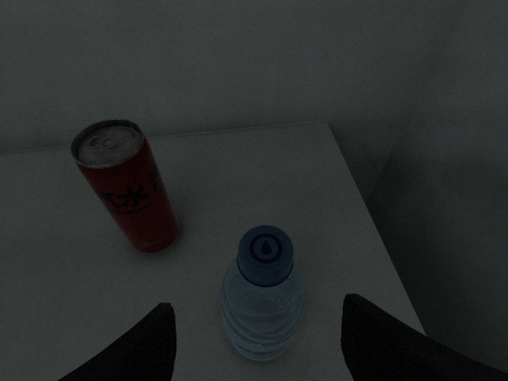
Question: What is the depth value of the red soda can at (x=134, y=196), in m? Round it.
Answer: Roughly 0.25 m

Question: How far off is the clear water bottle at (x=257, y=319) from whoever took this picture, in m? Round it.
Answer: Roughly 0.18 m

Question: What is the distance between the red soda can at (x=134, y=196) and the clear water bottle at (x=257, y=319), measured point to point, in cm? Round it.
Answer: Roughly 14 cm

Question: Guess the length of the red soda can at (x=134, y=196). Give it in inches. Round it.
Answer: Roughly 6 in

